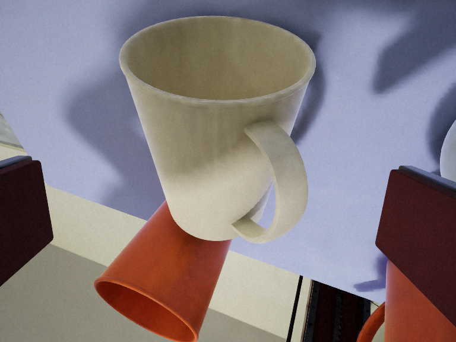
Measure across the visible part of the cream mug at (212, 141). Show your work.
Physical size ≈ 12.5 cm
Edge pixels: (206, 239), (220, 16)
Apparent size = √((220 - 206)² + (239 - 16)²) = 223 px
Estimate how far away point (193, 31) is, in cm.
14.5
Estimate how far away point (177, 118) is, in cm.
9.7
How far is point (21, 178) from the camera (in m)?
0.06
